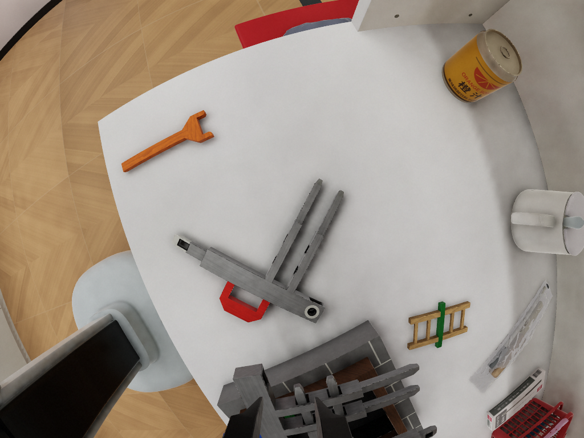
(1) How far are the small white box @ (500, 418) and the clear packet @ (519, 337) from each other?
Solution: 185 mm
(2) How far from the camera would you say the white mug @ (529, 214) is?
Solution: 209 mm
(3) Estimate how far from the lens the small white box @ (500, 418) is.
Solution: 268 mm
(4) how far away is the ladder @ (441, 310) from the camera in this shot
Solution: 266 mm
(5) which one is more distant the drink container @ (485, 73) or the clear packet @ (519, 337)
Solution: the clear packet
